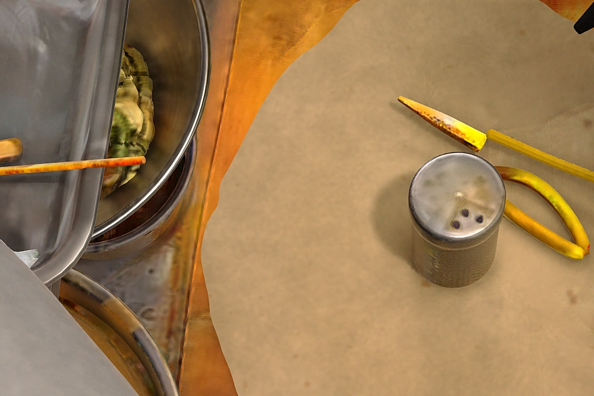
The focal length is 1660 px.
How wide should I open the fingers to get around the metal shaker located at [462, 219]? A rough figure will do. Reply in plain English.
Approximately 0.06 m.
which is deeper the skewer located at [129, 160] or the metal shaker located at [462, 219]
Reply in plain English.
The metal shaker sits farther back.
